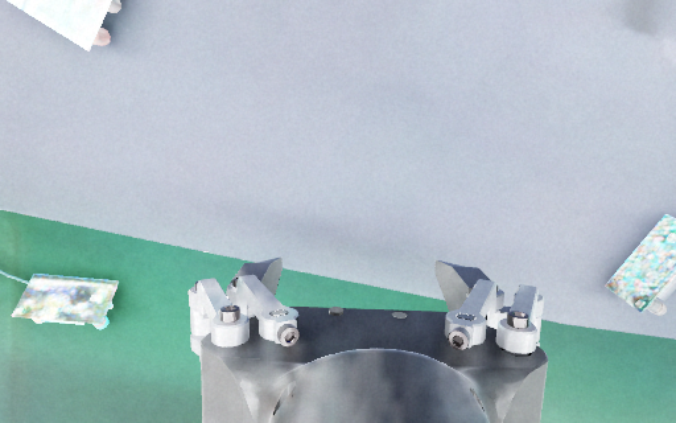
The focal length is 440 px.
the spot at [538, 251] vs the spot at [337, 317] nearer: the spot at [337, 317]
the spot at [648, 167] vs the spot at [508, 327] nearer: the spot at [508, 327]
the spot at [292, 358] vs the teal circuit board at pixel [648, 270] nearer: the spot at [292, 358]
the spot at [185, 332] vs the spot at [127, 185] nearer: the spot at [127, 185]
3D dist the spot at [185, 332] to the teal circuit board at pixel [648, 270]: 0.328 m
